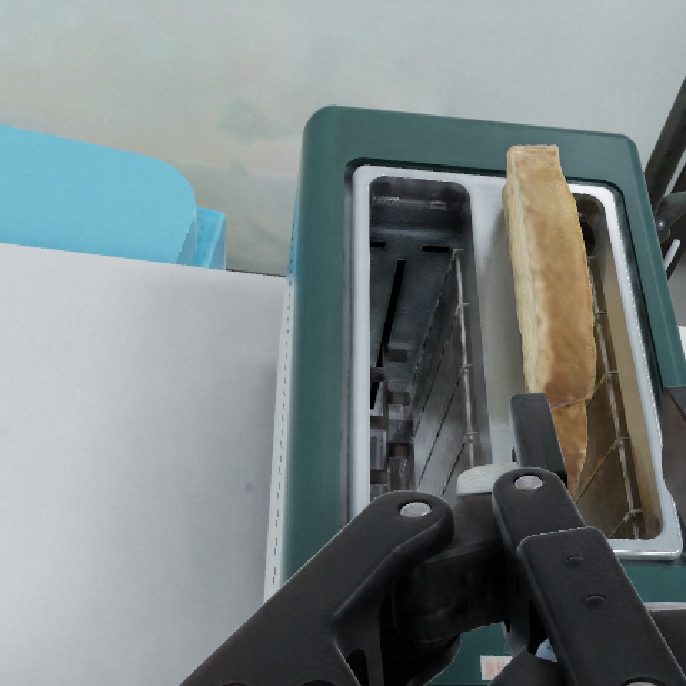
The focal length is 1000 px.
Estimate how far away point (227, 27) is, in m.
0.86
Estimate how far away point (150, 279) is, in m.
0.50
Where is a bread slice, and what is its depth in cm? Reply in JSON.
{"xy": [565, 273], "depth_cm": 26.8}
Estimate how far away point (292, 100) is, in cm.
92.4
